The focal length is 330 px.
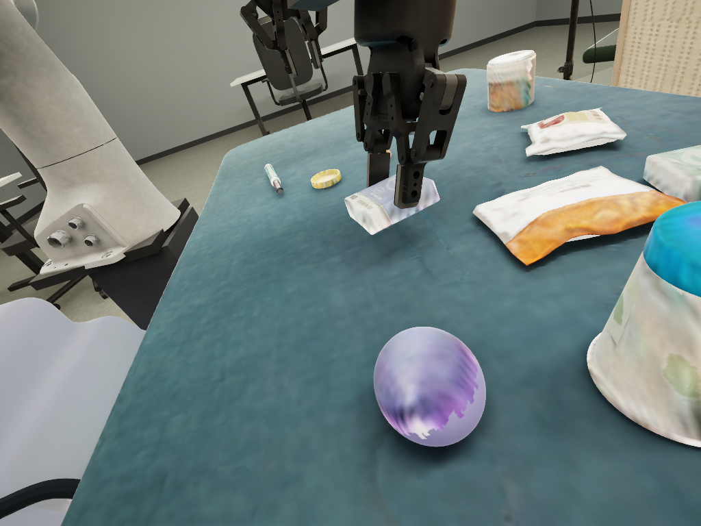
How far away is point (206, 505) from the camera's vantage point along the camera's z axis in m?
0.187

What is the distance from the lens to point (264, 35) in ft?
1.570

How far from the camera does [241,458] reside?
203 millimetres

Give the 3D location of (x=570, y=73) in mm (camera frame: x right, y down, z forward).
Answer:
(669, -575, 996)

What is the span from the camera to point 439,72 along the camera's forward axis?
0.225m

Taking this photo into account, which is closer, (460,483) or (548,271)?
(460,483)

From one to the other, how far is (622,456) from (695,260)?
0.099 metres

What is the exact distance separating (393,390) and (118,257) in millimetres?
490

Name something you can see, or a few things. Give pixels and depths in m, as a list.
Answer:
- white snack packet (567,127): 0.380 m
- cylindrical container (508,79): 0.515 m
- purple ball (414,390): 0.151 m

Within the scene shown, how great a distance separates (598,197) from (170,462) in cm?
37.2

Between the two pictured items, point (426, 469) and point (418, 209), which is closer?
point (426, 469)

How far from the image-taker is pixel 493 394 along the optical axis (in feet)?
0.627

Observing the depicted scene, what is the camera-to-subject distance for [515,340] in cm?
21.4

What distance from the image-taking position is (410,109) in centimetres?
25.4

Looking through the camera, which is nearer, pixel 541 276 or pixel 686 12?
pixel 541 276

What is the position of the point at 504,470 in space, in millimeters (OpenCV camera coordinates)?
(76, 102, 161)

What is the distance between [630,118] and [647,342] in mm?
406

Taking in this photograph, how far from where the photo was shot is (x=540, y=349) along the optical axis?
20.5cm
